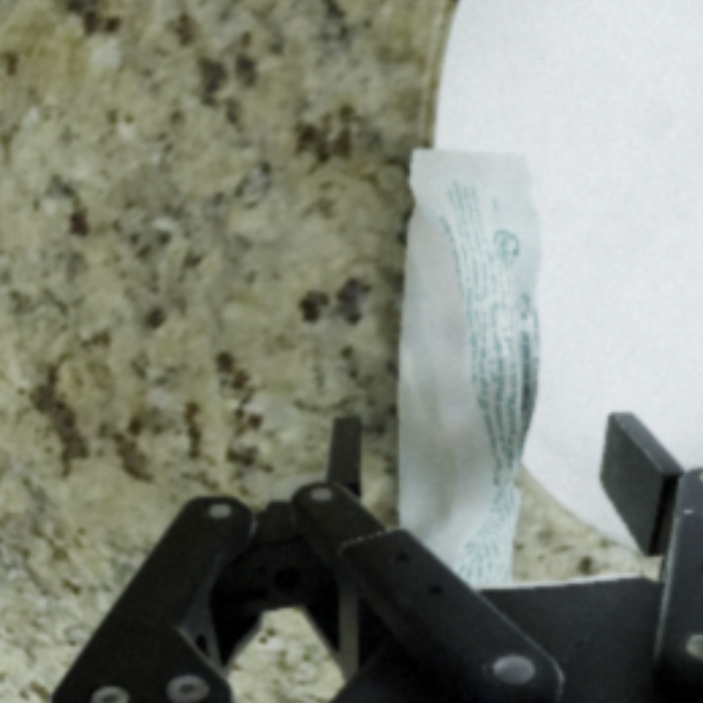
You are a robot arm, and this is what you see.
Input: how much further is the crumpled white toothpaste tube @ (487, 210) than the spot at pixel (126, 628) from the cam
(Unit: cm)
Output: 7 centimetres.
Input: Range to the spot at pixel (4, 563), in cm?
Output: 22 centimetres.
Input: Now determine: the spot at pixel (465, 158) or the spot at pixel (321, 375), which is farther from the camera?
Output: The spot at pixel (321, 375).
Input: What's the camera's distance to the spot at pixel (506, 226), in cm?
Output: 16 centimetres.
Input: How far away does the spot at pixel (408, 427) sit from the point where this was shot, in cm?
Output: 18 centimetres.
